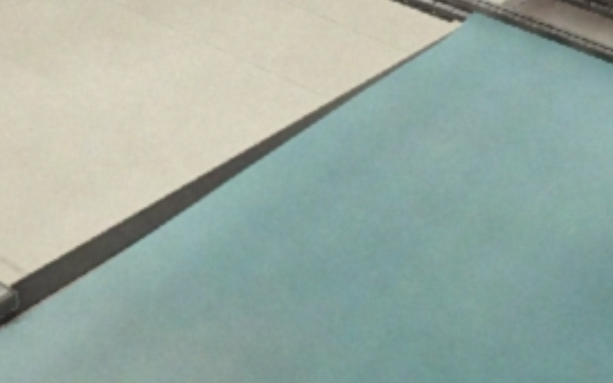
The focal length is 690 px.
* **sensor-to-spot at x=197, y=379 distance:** 24 cm
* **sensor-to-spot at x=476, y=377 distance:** 25 cm
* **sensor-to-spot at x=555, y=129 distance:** 43 cm
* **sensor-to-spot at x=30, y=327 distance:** 25 cm
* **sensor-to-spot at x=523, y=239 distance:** 33 cm
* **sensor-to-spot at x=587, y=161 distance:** 40 cm
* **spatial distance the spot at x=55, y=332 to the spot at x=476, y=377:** 15 cm
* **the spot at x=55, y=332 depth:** 25 cm
